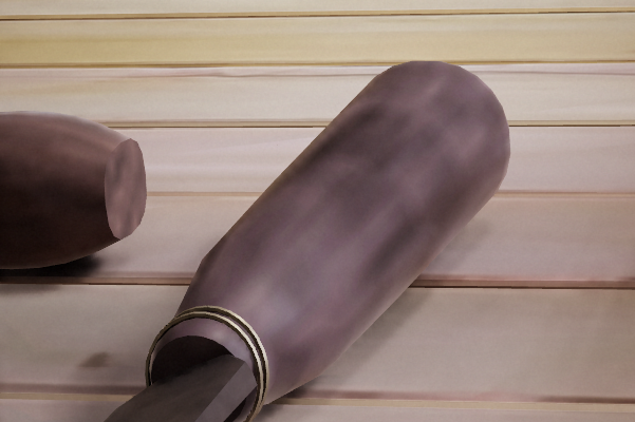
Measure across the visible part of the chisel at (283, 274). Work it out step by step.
Real size: about 3.8 cm
Edges: (232, 226), (354, 341)
Size in the image = sqrt((354 - 232)^2 + (341 - 226)^2) = 168 px
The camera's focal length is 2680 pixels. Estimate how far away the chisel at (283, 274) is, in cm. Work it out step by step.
Distance = focal length * real size / size in the image = 2680 * 3.8 / 168 = 60.6 cm
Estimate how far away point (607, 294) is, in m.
0.66
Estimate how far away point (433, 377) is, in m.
0.61
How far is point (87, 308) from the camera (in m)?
0.67
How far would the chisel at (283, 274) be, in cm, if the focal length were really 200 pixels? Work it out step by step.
Distance = focal length * real size / size in the image = 200 * 3.8 / 168 = 4.5 cm
